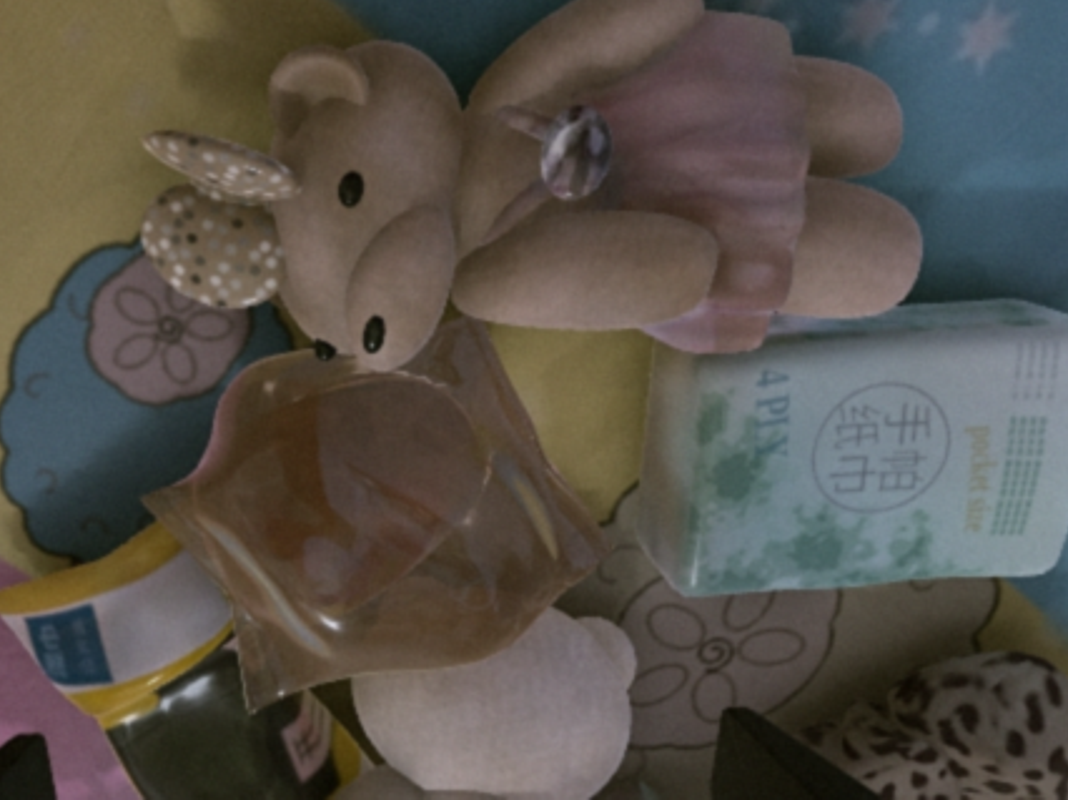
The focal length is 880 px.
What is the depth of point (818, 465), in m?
0.164
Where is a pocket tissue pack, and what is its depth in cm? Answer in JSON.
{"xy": [886, 437], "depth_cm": 16.3}
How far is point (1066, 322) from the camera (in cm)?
16.1
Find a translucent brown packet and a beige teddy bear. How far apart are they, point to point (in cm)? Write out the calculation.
Translucent brown packet: at (352, 547), depth ≈ 12.9 cm
Beige teddy bear: at (625, 106), depth ≈ 14.1 cm
Offset in the image plane ≈ 8.0 cm
Depth offset = 14.1 - 12.9 = 1.2 cm
Straight-line distance = √(offset in the image plane² + depth offset²) = √(8.0² + 1.2²) = 8.1 cm
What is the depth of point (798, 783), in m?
0.085
